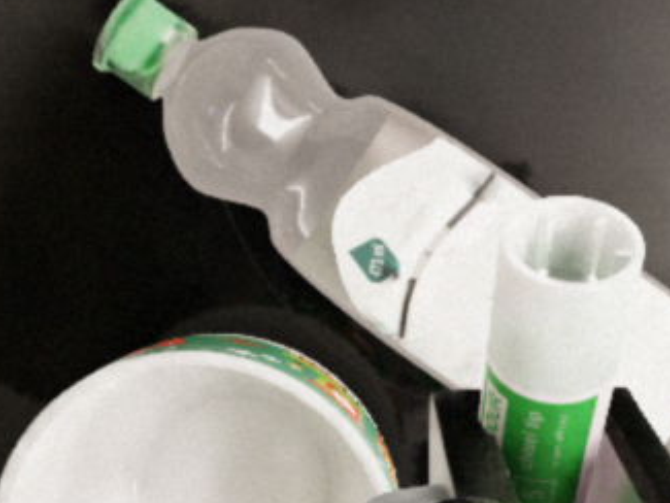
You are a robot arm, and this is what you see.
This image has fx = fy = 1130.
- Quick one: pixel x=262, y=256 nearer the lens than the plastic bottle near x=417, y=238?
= no
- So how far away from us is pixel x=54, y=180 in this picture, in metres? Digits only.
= 0.406
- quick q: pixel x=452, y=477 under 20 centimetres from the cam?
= yes
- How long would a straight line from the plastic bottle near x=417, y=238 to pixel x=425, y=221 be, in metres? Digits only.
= 0.006
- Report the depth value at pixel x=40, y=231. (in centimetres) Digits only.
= 40.7
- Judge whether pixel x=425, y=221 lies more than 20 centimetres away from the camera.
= yes
